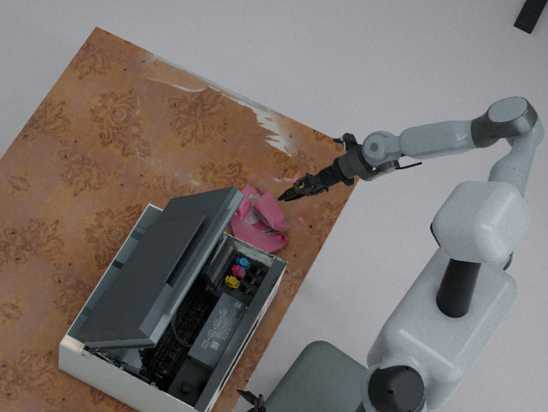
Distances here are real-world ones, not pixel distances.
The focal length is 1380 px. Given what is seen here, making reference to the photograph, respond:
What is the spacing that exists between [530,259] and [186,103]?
1422mm

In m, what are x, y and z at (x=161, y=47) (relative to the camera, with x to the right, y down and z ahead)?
(-0.389, -0.545, 4.735)

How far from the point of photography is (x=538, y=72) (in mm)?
4931

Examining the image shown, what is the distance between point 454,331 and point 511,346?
160.9cm

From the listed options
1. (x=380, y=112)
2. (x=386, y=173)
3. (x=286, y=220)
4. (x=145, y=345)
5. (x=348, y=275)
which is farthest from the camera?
(x=380, y=112)

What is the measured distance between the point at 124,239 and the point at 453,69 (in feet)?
5.821

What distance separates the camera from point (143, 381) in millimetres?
3170

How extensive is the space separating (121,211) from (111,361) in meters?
0.528

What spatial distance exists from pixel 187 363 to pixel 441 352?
71.1cm

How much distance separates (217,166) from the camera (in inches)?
145.37

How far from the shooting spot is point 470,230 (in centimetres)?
259.6

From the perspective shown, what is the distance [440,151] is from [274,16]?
5.623 feet

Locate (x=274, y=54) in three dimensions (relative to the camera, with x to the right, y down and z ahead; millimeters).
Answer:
(0, -527, 4793)

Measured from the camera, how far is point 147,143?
12.110ft

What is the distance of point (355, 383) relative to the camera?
3.977 m

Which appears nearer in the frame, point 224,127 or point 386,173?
point 386,173

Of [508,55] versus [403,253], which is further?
[508,55]

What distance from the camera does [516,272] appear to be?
14.874ft

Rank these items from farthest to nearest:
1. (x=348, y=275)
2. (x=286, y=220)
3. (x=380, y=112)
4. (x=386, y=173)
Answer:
(x=380, y=112)
(x=348, y=275)
(x=286, y=220)
(x=386, y=173)

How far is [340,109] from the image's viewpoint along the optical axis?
15.509 feet

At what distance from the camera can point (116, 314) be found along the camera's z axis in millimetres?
3086

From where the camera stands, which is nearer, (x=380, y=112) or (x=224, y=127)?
(x=224, y=127)

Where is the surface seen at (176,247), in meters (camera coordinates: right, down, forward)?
(-0.222, 0.093, 3.117)
